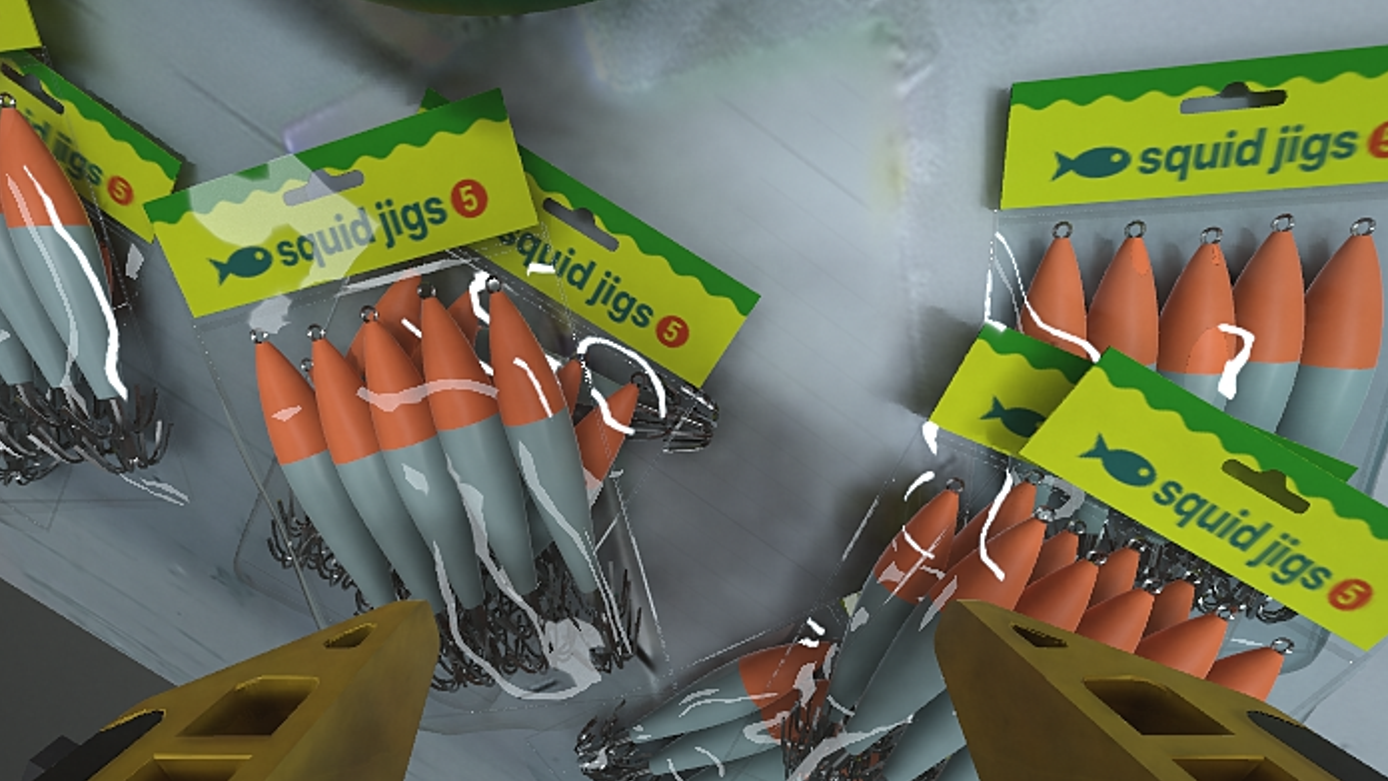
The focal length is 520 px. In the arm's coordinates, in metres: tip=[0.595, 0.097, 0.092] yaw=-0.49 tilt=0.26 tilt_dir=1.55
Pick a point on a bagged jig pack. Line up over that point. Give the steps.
Bagged jig pack: at (370, 264)
Where the gripper would land: (701, 449)
Offset right in the image ~ -0.079 m
Offset up in the image ~ 0.061 m
Image right, in the arm's axes = (cos(yaw), sin(yaw)) = (cos(-0.49), sin(-0.49)) = (0.882, -0.471)
Image up, in the arm's axes = (-sin(yaw), cos(yaw)) = (0.471, 0.882)
Move = offset right * image right + offset up * image up = -0.079 * (0.882, -0.471) + 0.061 * (0.471, 0.882) = (-0.041, 0.091) m
Goal = tip + move = (0.595, 0.097) + (-0.041, 0.091) = (0.554, 0.188) m
Length of the move = sqrt((-0.041)**2 + 0.091**2) = 0.100 m
Lined up to begin with (within 0.02 m)? 0.100 >= 0.02, so no
